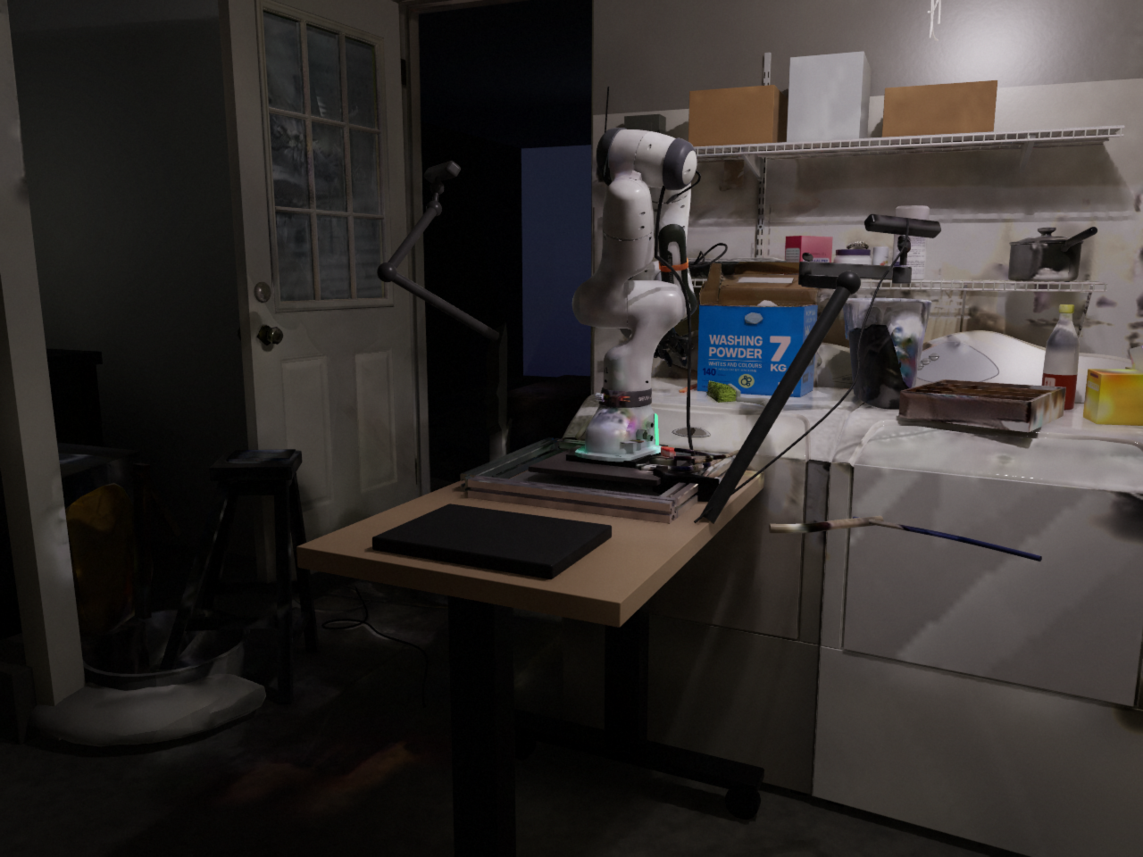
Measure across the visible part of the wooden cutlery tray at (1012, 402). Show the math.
Physical size: about 36.7 cm
Edges: (900, 400), (1063, 410)
Apparent size = sqrt((1063 - 900)^2 + (410 - 400)^2) = 163 px
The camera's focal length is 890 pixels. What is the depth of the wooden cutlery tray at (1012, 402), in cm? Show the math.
Depth = focal length * physical size / apparent size = 890 * 36.7 / 163 = 200.4 cm
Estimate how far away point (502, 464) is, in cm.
196.9
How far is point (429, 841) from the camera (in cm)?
201.9
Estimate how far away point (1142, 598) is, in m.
1.743
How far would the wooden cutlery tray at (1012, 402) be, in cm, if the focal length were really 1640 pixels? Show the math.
Depth = focal length * physical size / apparent size = 1640 * 36.7 / 163 = 369.3 cm
